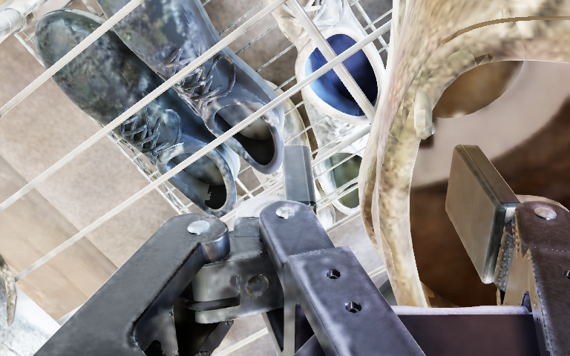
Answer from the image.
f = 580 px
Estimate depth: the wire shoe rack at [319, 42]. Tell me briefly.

Maybe 21.7 centimetres.

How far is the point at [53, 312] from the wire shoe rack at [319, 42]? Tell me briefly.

Around 97.6 centimetres.

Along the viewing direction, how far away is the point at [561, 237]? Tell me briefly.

About 11.7 centimetres from the camera.

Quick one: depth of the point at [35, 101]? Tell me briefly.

Close to 85.7 centimetres.

